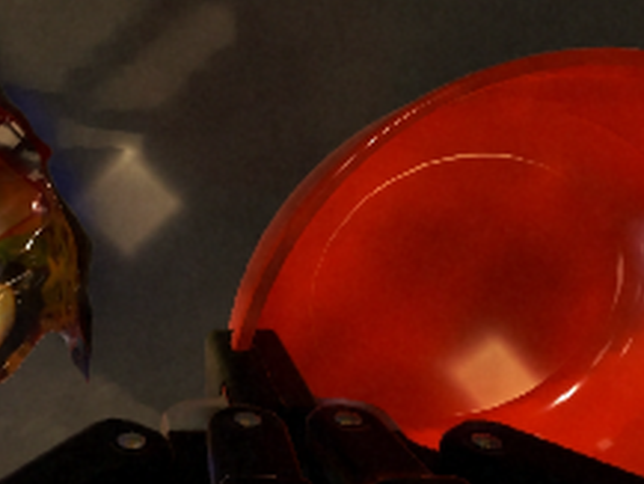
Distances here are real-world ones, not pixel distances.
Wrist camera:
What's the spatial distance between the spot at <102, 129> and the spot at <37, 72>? 1.2 in
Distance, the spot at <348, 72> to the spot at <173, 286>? 3.9 in
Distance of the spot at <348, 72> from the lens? 11.5 in
